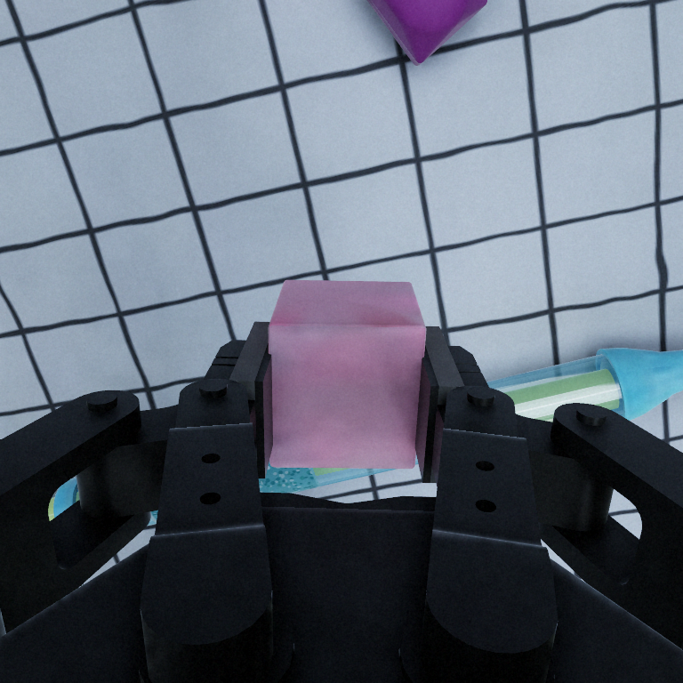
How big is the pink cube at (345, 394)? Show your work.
True size ≈ 4.6 cm
Edges: (345, 467), (347, 281)
Size in the image = √((347 - 345)² + (467 - 281)²) = 186 px
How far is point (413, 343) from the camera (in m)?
0.13
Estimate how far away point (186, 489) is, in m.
0.08
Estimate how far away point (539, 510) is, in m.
0.11
